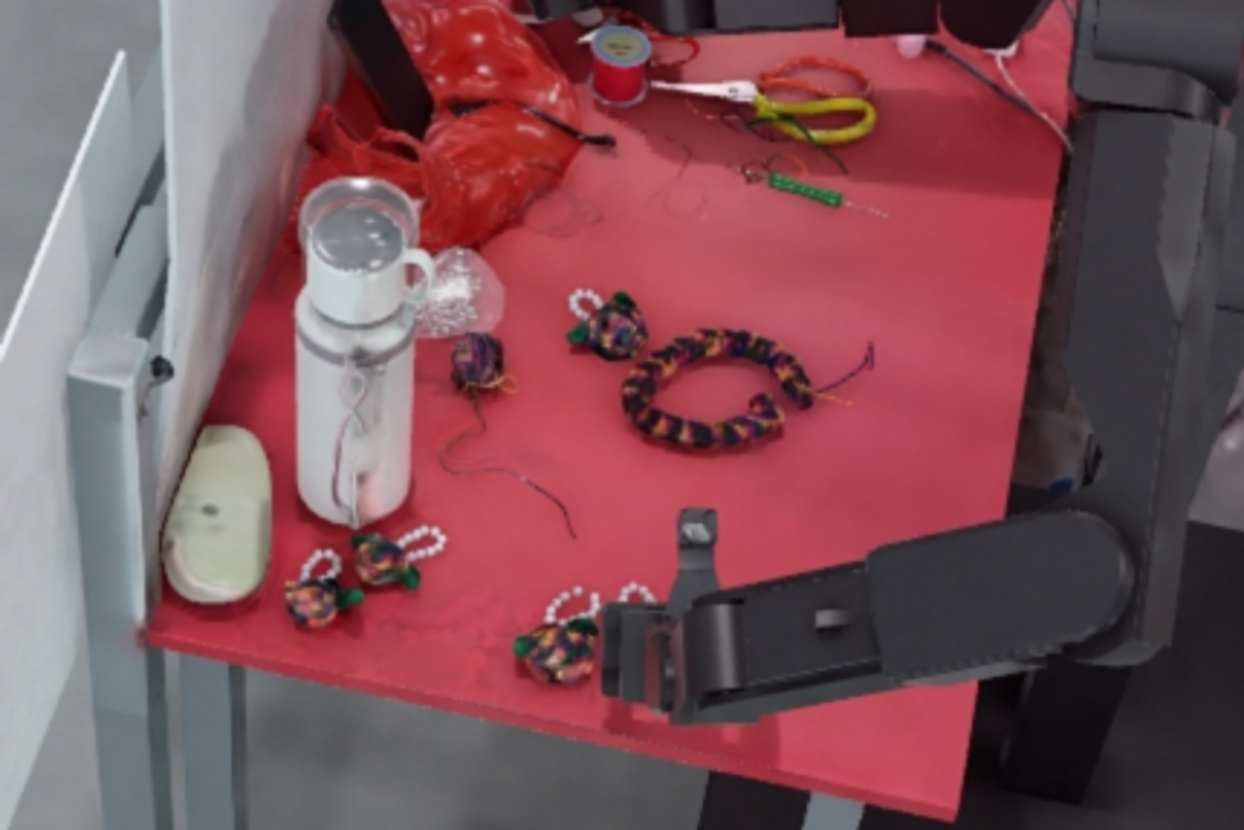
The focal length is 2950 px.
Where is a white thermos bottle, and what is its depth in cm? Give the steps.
Location: (357, 452)
Endpoints: (355, 323), (355, 529)
Span in pixels = 529 - 323 = 206 px
Actual span ~ 14.5 cm
Distance from the camera = focal length * actual span / span in pixels = 2950 * 14.5 / 206 = 207.6 cm
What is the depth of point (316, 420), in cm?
213.1
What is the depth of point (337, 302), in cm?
203.8
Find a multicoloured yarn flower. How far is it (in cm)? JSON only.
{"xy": [308, 594], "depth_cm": 214.0}
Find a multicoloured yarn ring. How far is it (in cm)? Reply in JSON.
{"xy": [640, 415], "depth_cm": 230.6}
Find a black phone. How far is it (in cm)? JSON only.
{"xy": [374, 44], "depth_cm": 240.4}
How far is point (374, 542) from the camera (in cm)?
217.6
